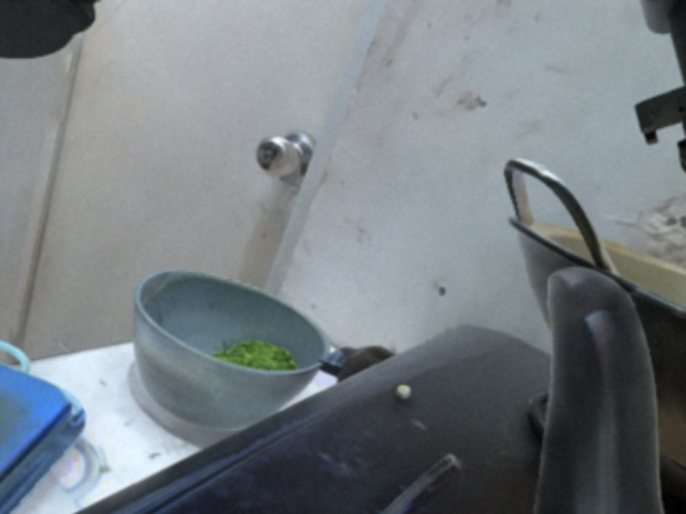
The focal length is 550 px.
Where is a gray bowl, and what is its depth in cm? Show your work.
Pixel: (187, 379)
Endpoints: (133, 325), (309, 383)
Apparent size = sqrt((309 - 133)^2 + (383 - 325)^2) = 185 px
Actual size ≈ 13.6 cm
Distance from the camera = focal length * actual size / apparent size = 550 * 13.6 / 185 = 40.4 cm
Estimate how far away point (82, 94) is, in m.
1.012
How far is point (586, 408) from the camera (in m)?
0.132
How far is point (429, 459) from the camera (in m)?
0.252
